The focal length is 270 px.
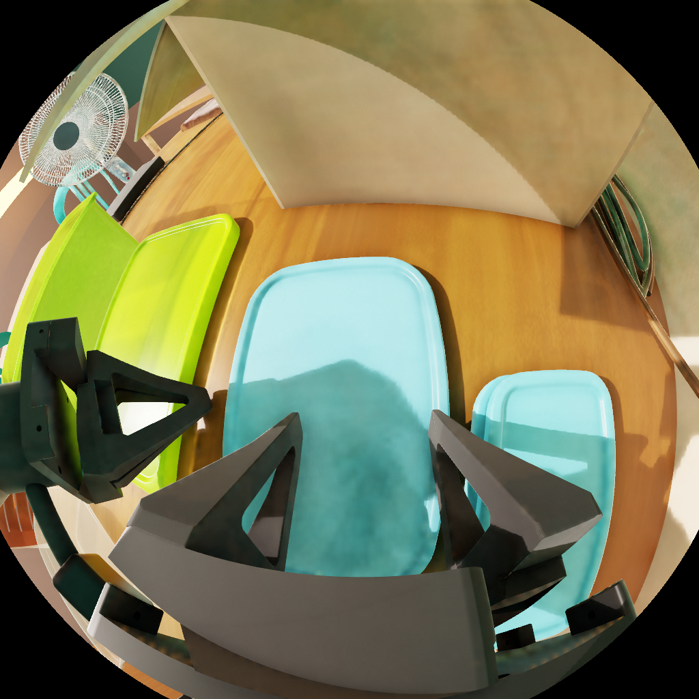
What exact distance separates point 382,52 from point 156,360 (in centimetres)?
23.7

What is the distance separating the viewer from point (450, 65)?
0.230 feet

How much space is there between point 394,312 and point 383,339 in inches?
0.65

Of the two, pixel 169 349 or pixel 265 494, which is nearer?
pixel 265 494

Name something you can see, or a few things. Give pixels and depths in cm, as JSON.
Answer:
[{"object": "brown cable", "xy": [652, 321], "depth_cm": 8.4}, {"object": "green plastic lid", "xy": [149, 333], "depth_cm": 17.8}, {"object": "electric fan", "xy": [120, 166], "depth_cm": 58.5}]

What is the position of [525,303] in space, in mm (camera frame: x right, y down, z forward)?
(103, -27, 134)

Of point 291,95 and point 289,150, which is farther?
point 289,150

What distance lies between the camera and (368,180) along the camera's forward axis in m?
0.160

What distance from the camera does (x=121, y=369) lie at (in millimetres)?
110

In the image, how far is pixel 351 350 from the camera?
5.59 inches

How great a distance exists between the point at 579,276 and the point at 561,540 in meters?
0.172

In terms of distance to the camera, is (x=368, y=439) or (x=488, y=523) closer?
(x=488, y=523)

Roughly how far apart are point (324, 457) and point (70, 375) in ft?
0.446

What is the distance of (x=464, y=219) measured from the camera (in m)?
0.161

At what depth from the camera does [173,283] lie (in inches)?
7.43

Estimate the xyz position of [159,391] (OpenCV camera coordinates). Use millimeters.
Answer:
(-109, 24, 128)

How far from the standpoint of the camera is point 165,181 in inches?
11.84

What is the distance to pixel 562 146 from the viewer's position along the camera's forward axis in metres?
0.088
